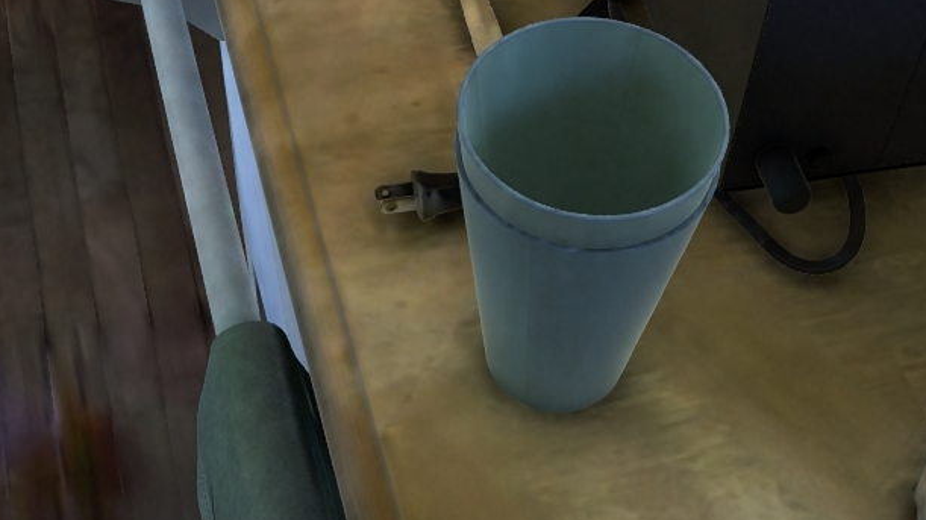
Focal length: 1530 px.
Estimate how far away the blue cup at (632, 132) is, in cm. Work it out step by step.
True span ≈ 8.8 cm
Edge pixels: (459, 132), (728, 132)
Span in the image = 728 − 459 = 269 px
Distance = focal length × true span / span in the image = 1530 × 8.8 / 269 = 50.1 cm
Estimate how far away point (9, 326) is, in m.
1.706
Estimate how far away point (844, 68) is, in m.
0.589
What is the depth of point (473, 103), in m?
0.519
